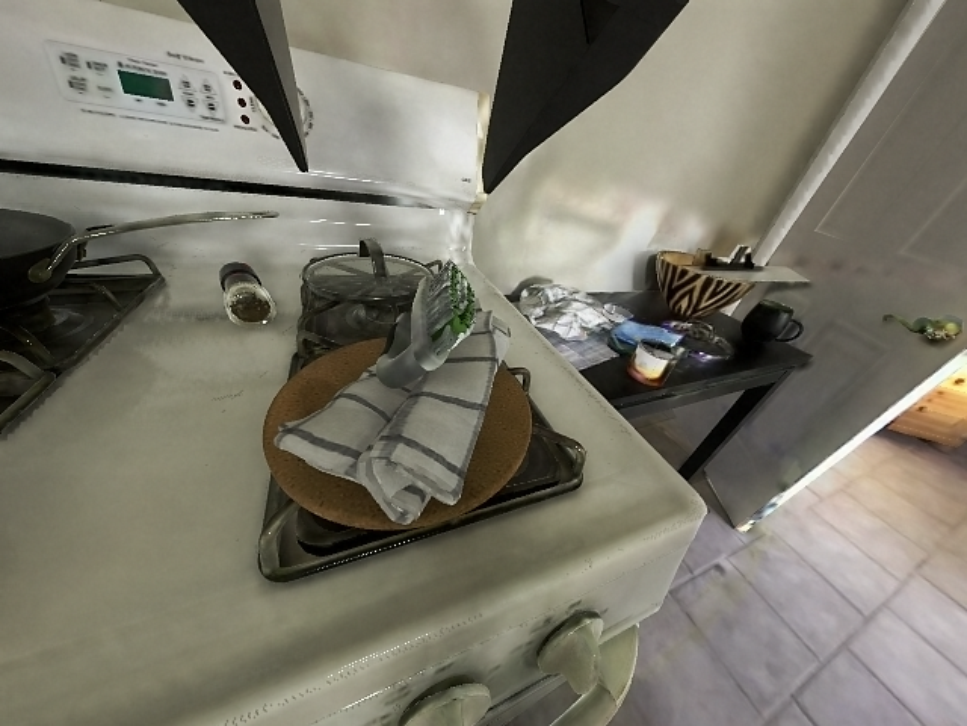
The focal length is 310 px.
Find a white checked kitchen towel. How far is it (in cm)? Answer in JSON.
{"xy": [392, 427], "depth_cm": 13.2}
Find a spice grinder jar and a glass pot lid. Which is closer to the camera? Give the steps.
Spice grinder jar: at (248, 292), depth: about 32.9 cm
Glass pot lid: at (386, 282), depth: about 37.0 cm
Comparison: 32.9 < 37.0
Answer: spice grinder jar
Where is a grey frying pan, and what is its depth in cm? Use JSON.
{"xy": [32, 265], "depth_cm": 25.5}
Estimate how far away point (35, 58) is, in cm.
31.9
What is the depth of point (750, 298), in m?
1.381
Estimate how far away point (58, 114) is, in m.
0.336
